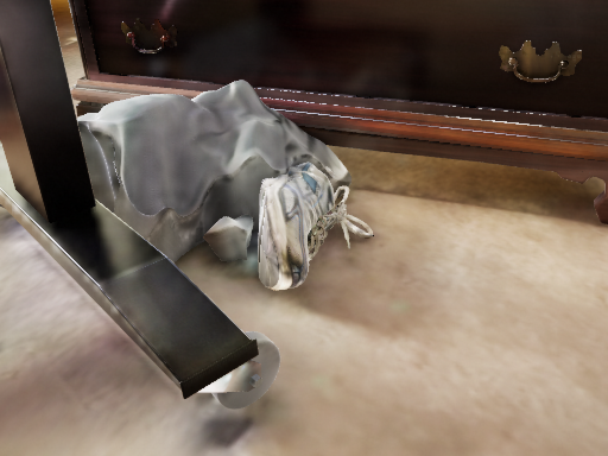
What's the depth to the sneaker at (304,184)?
Around 31.4 inches.
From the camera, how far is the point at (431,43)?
Around 32.2 inches.
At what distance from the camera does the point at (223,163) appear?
Around 31.2 inches.
